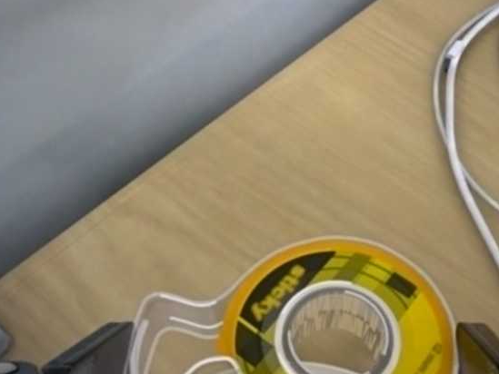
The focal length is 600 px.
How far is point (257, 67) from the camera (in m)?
0.35
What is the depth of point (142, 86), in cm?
28.4
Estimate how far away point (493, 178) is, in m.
0.29
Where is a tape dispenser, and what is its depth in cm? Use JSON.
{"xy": [322, 293], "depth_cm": 13.9}
